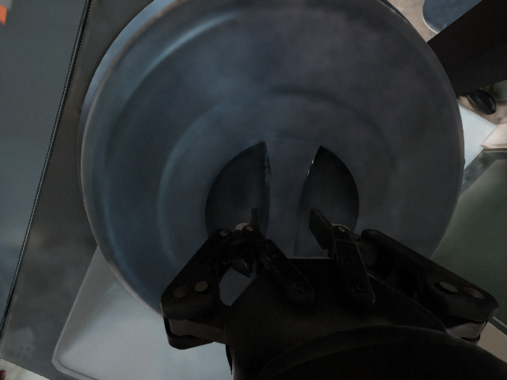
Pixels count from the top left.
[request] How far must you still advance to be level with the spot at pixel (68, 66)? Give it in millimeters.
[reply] ~48 mm.
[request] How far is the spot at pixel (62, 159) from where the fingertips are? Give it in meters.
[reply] ~0.269 m.
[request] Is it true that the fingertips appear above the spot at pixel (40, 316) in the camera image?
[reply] Yes.
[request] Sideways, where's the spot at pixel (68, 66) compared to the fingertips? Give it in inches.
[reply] Left by 8.8 in.
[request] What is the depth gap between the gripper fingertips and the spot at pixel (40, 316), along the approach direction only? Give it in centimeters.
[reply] ~3.3 cm.
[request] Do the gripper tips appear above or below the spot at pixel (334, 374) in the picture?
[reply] Above.
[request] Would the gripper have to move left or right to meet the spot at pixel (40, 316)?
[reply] Left.
